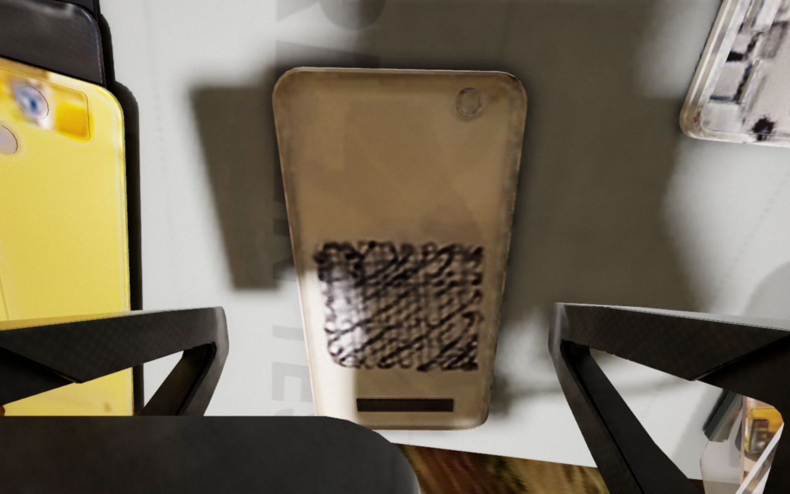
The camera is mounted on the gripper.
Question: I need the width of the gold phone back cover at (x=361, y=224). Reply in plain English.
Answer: Edge to edge, the gold phone back cover at (x=361, y=224) spans 71 mm.

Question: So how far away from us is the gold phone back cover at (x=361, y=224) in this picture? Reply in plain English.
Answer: Looking through the camera, the gold phone back cover at (x=361, y=224) is about 116 mm away.

